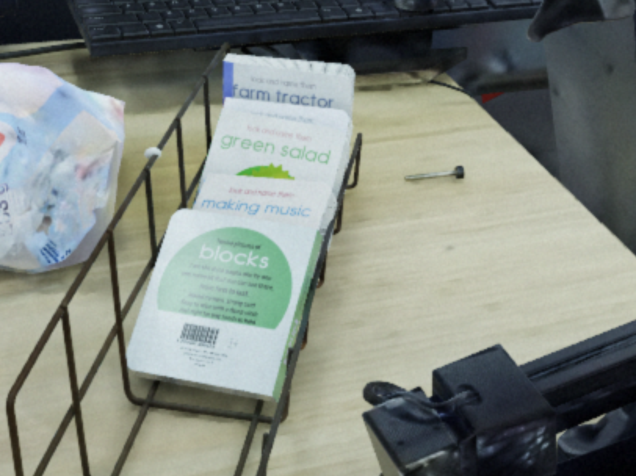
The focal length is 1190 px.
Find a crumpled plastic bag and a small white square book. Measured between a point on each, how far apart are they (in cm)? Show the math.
Crumpled plastic bag: at (25, 209), depth ≈ 71.9 cm
Small white square book: at (205, 304), depth ≈ 66.7 cm
Gap across the image ≈ 12.9 cm
Depth gap = 71.9 − 66.7 = 5.2 cm
Distance = √(gap across the image² + depth gap²) = √(12.9² + 5.2²) = 13.9 cm
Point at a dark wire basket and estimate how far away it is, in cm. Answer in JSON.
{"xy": [80, 393], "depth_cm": 57.8}
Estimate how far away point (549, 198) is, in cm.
89.5
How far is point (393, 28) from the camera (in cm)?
102.1
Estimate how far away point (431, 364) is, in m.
0.707
